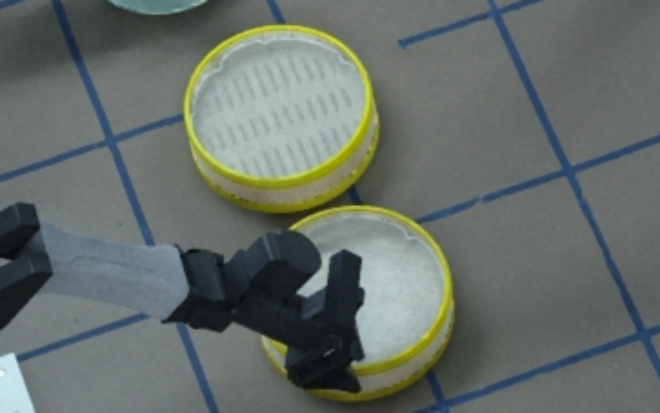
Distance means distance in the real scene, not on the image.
Question: Work out how far point <419, 231> is from point <10, 179>. A rough figure will do.
Answer: approx 0.5 metres

Question: Measure how far point <644, 77> and point <295, 33> are from each other. A rough figure will do.
Answer: Close to 0.4 metres.

Question: how far away is point <10, 179> from the camera in this shot
A rough figure will do.
Answer: The camera is 4.7 metres from point <10, 179>.

